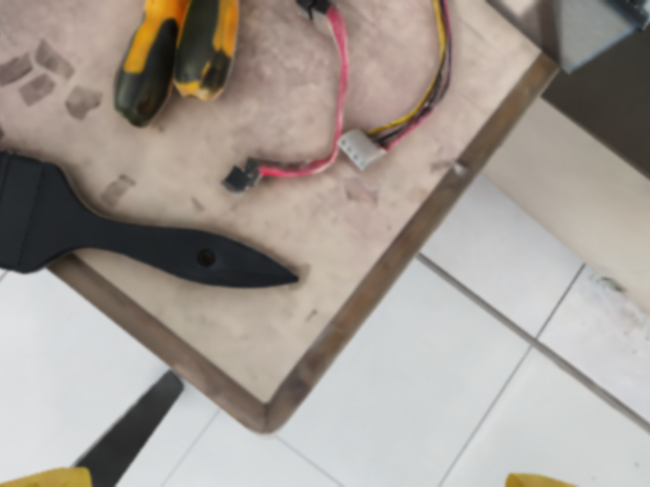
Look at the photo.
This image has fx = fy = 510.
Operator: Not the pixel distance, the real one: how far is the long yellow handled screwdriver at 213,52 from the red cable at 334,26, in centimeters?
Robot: About 6.4 cm
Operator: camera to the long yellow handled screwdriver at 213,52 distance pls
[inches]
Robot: About 10.3 in
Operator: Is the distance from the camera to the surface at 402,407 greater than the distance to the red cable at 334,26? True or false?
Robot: True
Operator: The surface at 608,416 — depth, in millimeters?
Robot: About 977 mm
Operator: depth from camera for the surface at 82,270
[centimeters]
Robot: About 28.3 cm
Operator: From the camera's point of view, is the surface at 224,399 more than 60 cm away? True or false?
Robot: False
